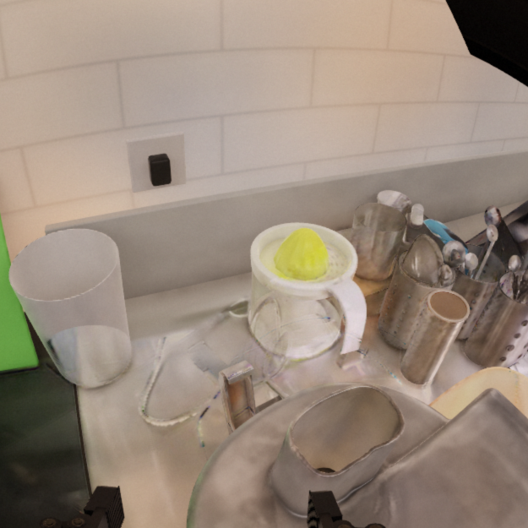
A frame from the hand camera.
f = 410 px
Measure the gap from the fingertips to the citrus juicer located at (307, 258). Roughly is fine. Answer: ~0.44 m
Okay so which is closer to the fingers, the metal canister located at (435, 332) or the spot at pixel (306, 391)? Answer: the spot at pixel (306, 391)
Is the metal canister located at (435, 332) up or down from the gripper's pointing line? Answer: down
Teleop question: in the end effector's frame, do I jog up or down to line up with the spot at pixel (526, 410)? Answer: down
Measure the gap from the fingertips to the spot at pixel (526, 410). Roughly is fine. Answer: ~0.38 m
